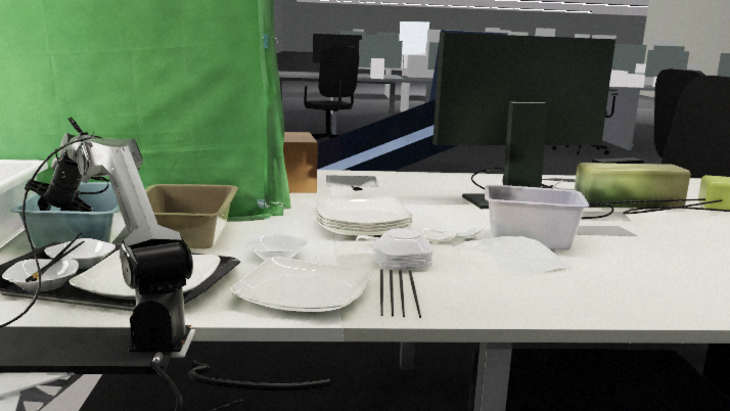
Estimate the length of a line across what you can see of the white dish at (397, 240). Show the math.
Physical size ≈ 12.0 cm
Edges: (374, 241), (428, 241)
Apparent size = 428 - 374 = 54 px
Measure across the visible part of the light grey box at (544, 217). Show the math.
Physical size ≈ 21.4 cm
Edges: (489, 214), (580, 220)
Apparent size = sqrt((580 - 489)^2 + (220 - 214)^2) = 91 px
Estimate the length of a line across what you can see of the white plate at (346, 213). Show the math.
Physical size ≈ 23.8 cm
Edges: (318, 211), (407, 210)
Apparent size = sqrt((407 - 318)^2 + (211 - 210)^2) = 89 px
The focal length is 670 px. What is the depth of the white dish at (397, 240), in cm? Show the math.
Distance from the camera = focal length * physical size / apparent size = 670 * 12.0 / 54 = 148.9 cm
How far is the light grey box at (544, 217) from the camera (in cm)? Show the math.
Distance from the camera = focal length * physical size / apparent size = 670 * 21.4 / 91 = 157.6 cm
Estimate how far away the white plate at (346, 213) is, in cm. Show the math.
Distance from the camera = focal length * physical size / apparent size = 670 * 23.8 / 89 = 179.2 cm
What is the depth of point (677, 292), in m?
1.38
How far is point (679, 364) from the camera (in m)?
1.51
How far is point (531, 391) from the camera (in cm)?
137.4
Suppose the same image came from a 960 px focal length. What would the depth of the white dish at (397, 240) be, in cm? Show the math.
Distance from the camera = focal length * physical size / apparent size = 960 * 12.0 / 54 = 213.3 cm
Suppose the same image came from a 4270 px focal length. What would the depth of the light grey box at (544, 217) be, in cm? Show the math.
Distance from the camera = focal length * physical size / apparent size = 4270 * 21.4 / 91 = 1004.2 cm
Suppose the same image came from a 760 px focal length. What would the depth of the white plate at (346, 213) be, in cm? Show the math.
Distance from the camera = focal length * physical size / apparent size = 760 * 23.8 / 89 = 203.2 cm
